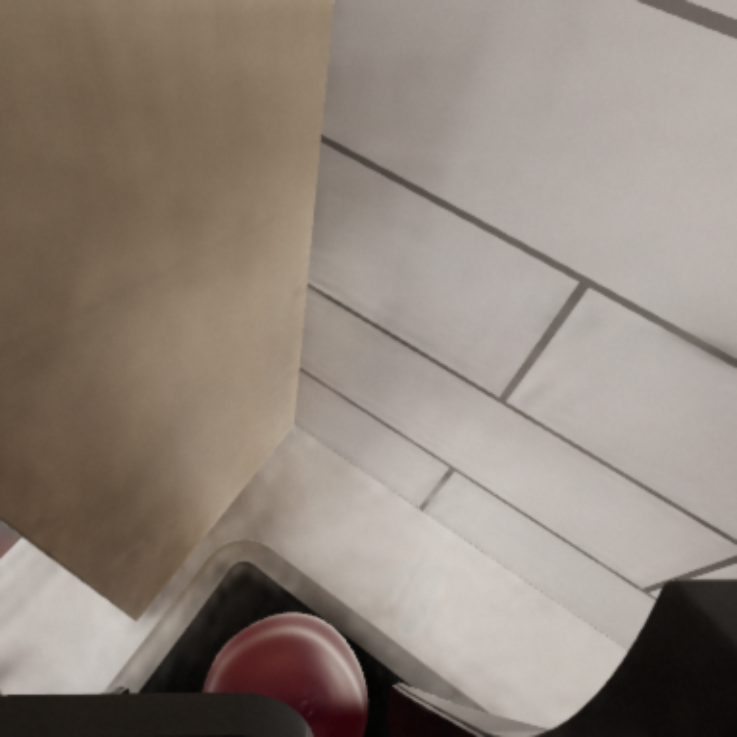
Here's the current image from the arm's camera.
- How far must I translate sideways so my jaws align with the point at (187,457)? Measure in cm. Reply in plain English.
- The side-to-side move that centers the gripper on the point at (187,457) is 1.5 centimetres to the left.
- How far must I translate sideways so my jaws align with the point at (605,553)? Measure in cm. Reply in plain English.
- The side-to-side move that centers the gripper on the point at (605,553) is 7.8 centimetres to the right.
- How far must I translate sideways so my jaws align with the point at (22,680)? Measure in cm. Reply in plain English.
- The side-to-side move that centers the gripper on the point at (22,680) is 6.2 centimetres to the left.
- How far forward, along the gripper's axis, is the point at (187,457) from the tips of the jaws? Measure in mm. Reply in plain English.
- The fingertips would draw even with the point at (187,457) after a forward move of 9 millimetres.
